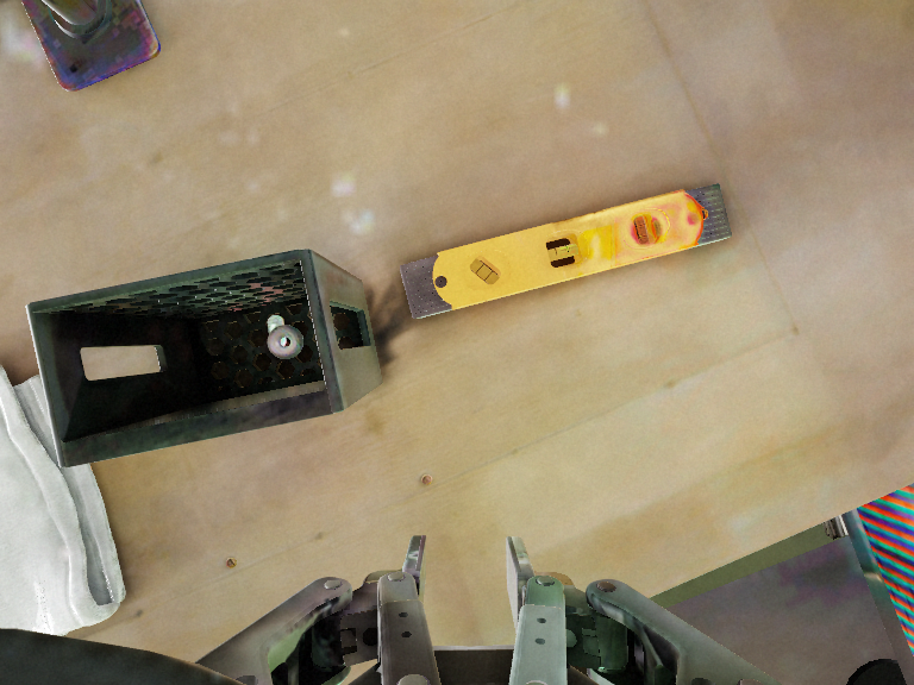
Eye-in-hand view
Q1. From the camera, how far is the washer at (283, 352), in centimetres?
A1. roughly 34.3 cm

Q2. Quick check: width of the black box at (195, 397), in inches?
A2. roughly 3.1 in

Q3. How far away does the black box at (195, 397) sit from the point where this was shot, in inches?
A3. roughly 13.3 in

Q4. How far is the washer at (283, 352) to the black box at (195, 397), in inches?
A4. roughly 2.7 in

